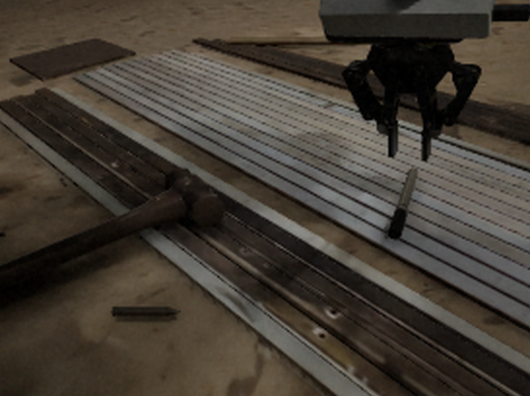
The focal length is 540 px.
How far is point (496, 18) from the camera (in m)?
0.410
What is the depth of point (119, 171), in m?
0.736
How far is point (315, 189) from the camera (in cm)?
66.9
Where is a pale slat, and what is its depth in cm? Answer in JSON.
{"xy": [505, 352], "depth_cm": 43.8}
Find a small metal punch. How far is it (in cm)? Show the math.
Position in the image: (136, 311)
Opposite edges: (110, 311), (180, 311)
Apparent size = 180 - 110 = 70 px
Physical size ≈ 6.6 cm
Depth = focal length × physical size / apparent size = 540 × 6.6 / 70 = 50.9 cm
